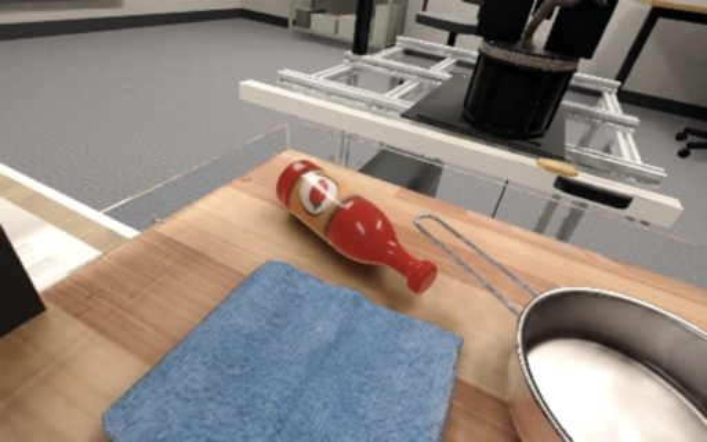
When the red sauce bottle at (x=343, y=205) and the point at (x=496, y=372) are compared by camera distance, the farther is the red sauce bottle at (x=343, y=205).
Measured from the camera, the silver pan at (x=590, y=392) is 15.9 cm away.
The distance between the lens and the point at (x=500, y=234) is 25.2 cm.
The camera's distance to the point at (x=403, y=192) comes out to 28.2 cm.
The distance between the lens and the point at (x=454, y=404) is 15.0 cm.
